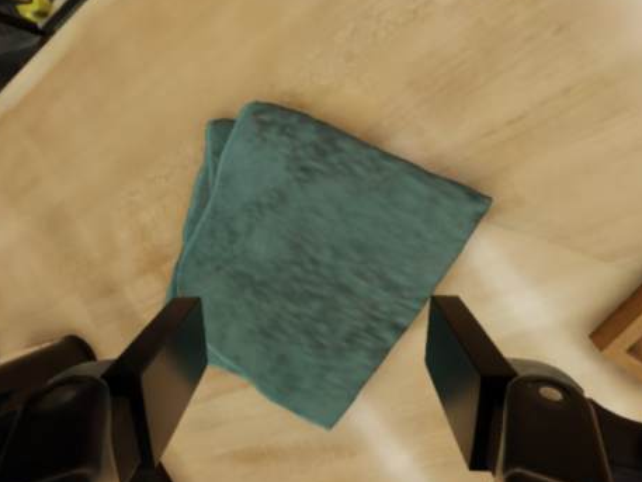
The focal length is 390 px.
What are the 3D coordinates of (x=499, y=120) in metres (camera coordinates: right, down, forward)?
(0.111, -0.075, 0.242)

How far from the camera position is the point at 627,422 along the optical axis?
6.0cm

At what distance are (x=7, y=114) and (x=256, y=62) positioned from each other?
0.281 m

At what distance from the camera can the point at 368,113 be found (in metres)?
0.269

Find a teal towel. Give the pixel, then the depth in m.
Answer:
(325,203), 0.261 m

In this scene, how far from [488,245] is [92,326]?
0.384 metres

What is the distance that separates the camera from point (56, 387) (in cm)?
6.1

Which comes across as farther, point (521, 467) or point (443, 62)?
point (443, 62)

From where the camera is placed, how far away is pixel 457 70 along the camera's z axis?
0.807 feet

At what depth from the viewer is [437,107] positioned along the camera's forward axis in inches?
9.97

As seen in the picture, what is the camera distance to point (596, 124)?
225mm

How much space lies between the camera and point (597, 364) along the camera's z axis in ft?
0.797

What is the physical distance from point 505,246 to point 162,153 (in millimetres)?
280

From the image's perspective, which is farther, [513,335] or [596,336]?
[513,335]

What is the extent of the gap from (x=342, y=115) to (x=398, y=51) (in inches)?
2.13

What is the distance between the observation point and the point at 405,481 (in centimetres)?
30.2

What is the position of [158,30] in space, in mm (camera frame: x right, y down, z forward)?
(-130, -169, 316)

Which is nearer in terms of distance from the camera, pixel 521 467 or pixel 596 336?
pixel 521 467
